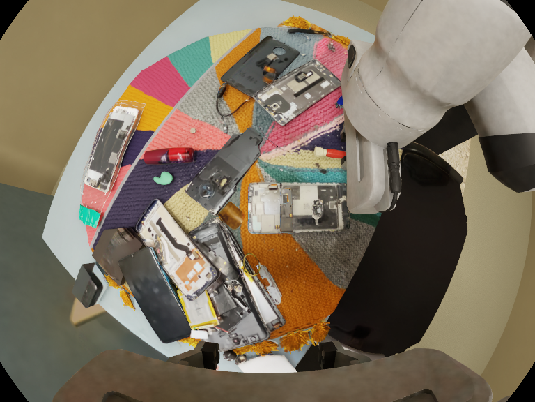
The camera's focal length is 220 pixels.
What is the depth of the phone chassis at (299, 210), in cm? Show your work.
True size ≈ 7.5 cm
Edge pixels: (299, 182), (299, 233)
Size in the image = 233 - 182 = 51 px
Depth = focal length * true size / size in the image = 220 * 7.5 / 51 = 32.4 cm
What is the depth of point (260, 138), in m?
0.328
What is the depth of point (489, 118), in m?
0.095
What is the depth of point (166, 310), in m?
0.281
